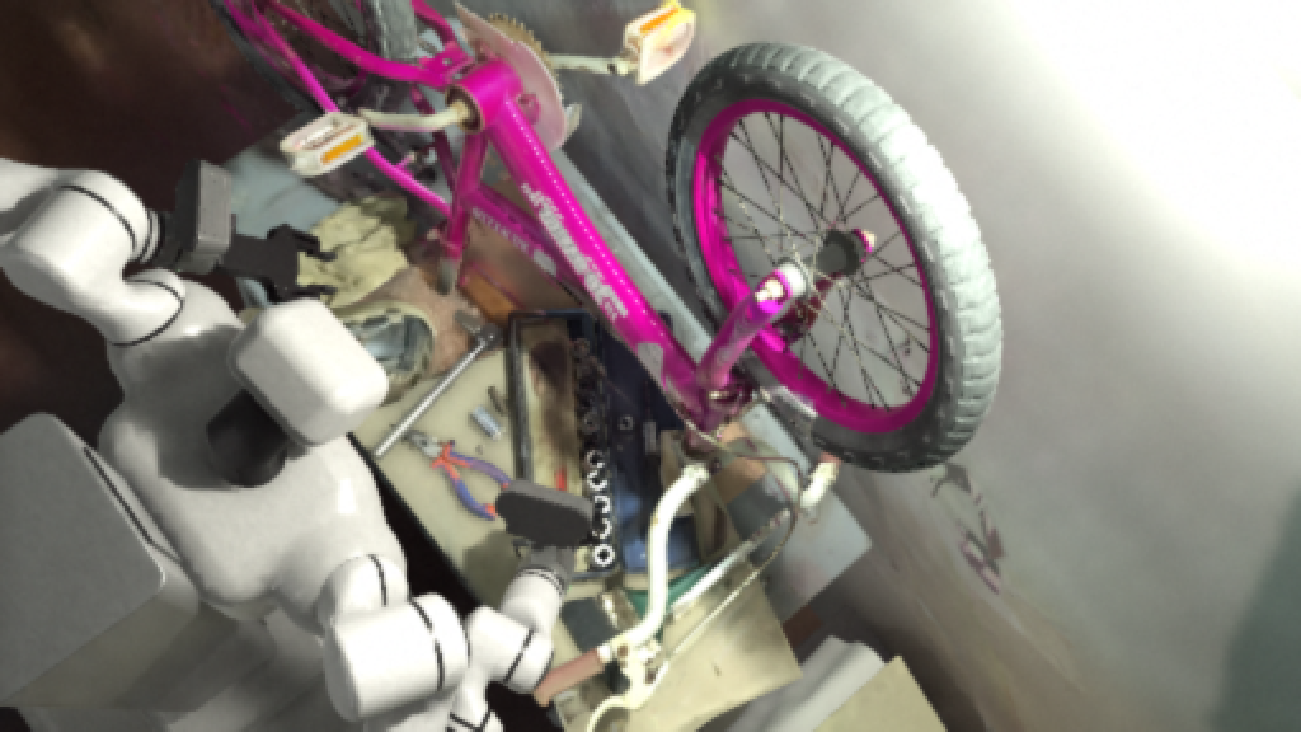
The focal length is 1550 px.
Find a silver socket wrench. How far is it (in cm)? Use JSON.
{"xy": [484, 339], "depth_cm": 192.1}
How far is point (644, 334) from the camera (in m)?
1.68
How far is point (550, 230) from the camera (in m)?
1.68
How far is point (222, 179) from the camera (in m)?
1.60
